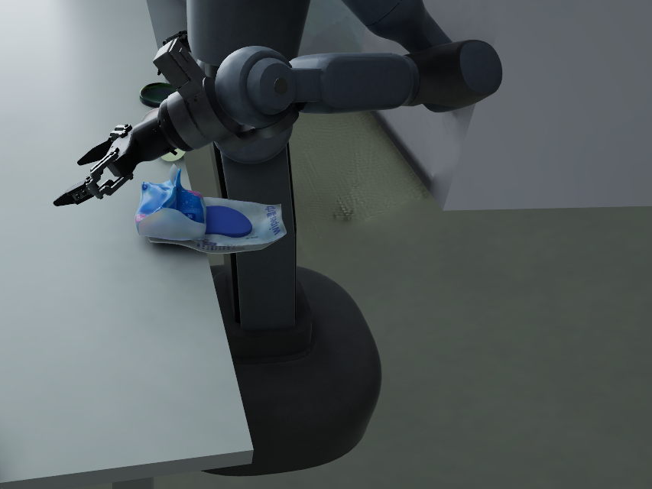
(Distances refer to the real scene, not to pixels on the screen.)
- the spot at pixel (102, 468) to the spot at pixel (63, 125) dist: 3 ft.
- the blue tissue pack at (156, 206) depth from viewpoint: 3 ft.
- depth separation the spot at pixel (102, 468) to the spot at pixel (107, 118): 2 ft.
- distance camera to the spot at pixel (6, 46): 5 ft.
